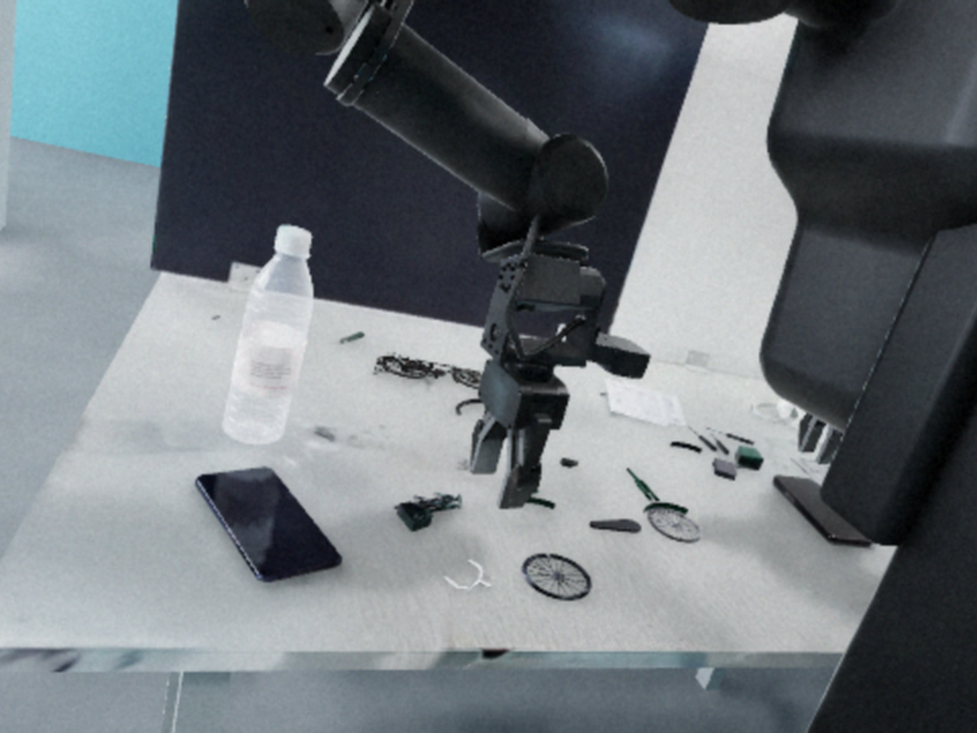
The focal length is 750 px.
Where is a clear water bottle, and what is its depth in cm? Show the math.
Pixel: (283, 322)
Edges: (252, 443), (290, 254)
Span in the image = sqrt((290 - 252)^2 + (443 - 254)^2) = 193 px
Actual span: about 20.5 cm
Distance = focal length * actual span / span in the image = 750 * 20.5 / 193 = 79.7 cm
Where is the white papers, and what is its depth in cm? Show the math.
Pixel: (668, 410)
Edges: (609, 393), (681, 413)
Span in the image = sqrt((681 - 609)^2 + (413 - 393)^2) = 75 px
Actual span: about 12.9 cm
Distance = focal length * actual span / span in the image = 750 * 12.9 / 75 = 129.0 cm
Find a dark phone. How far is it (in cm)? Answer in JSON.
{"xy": [265, 538], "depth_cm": 63.5}
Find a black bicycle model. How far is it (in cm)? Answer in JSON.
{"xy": [424, 369], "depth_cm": 107.2}
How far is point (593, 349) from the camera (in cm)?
72.0
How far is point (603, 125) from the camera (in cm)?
130.7
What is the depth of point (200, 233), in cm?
118.4
